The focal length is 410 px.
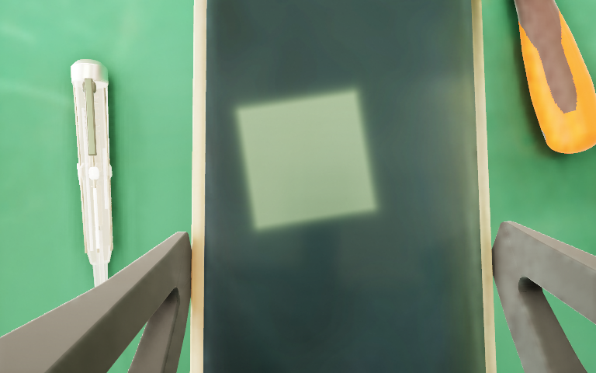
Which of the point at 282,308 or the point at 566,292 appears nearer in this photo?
the point at 566,292

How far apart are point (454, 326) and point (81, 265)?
0.17 metres

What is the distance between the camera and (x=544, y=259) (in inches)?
3.47

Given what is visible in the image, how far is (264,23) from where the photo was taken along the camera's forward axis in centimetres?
11.1

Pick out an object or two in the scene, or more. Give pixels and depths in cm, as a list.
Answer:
- orange screwdriver (545, 57): 18.0 cm
- small screwdriver (84, 80): 18.4 cm

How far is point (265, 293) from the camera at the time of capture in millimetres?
108

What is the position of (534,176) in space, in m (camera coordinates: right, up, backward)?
(0.115, 0.005, -0.198)

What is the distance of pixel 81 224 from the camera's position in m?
0.20

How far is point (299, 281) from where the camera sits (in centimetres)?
10.8

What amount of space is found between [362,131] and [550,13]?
0.436 feet

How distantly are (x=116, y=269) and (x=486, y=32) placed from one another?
21.5 centimetres

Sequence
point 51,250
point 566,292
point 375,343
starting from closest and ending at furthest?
point 566,292 < point 375,343 < point 51,250

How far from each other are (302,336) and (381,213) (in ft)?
0.13

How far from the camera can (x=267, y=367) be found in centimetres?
10.7

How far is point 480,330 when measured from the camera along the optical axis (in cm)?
10.8

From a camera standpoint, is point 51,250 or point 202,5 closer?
point 202,5

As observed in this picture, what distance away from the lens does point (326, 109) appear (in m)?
0.11

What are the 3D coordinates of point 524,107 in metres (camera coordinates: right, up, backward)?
(0.110, 0.038, -0.199)
